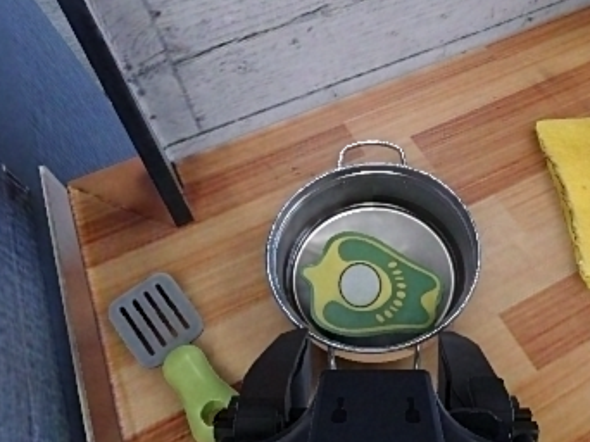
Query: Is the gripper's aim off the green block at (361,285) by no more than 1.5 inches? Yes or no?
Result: Yes.
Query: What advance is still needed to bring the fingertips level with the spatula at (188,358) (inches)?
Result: Approx. 0.7 inches.
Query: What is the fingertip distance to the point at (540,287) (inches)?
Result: Approx. 4.0 inches.
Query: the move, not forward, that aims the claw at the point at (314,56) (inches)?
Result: Left: 1.3 inches; up: 4.8 inches.
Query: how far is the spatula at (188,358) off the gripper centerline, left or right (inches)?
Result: Left: 3.2 inches.
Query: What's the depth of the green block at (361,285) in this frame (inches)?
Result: Approx. 8.9 inches.
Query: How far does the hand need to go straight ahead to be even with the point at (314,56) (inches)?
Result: Approx. 5.0 inches.
